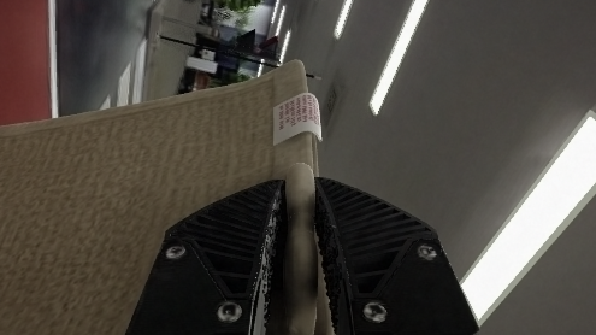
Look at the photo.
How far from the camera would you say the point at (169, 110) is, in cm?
Around 23 centimeters.
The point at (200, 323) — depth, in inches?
Around 3 inches.
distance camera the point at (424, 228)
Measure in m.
Around 0.12 meters.
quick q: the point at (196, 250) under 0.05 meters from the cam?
No.
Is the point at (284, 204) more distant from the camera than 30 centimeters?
No.
